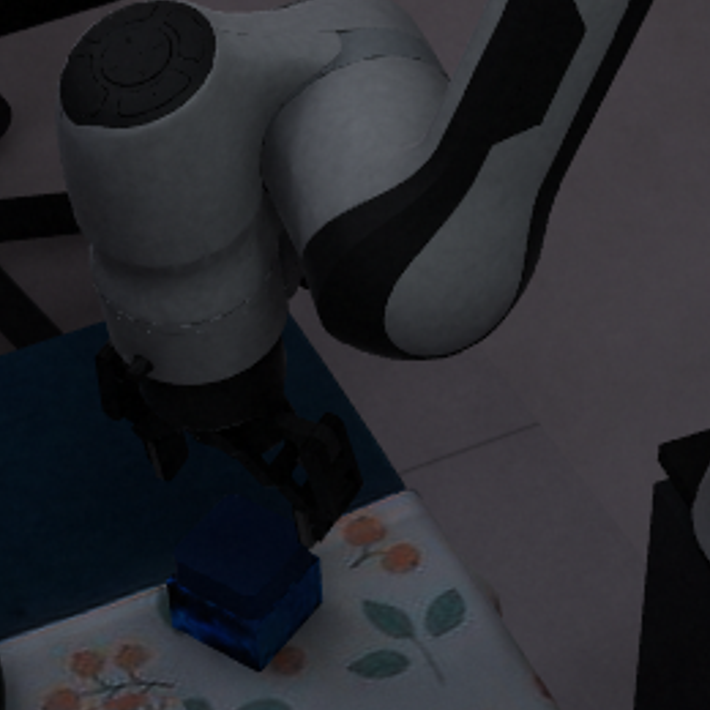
So how far away from us is the blue box located at (241,596) in this picture, in centimetres? 128.0 cm
what is distance between the point at (410,498) and the point at (189,703)
(Unit: centimetres) 19.4 cm
Please estimate how far the blue box located at (241,596) lies from the point at (157,173). (Unit: centimetres) 34.4 cm
Give the depth of the point at (55,217) relative to the camera. (Unit: centimetres) 255.5 cm
Roughly how far is the point at (318,184) from the point at (118,28) in the actual scene, in centimetres? 10.9 cm
how about the point at (118,28), is it farther than 230 cm from the camera
Return a boolean. false
Estimate how far the point at (449,157) lies from the point at (55,217) in the physical scene. (Unit: centimetres) 163.1 cm
Give me the range from the camera to the point at (318,184). (Unit: centimetres) 101.2 cm
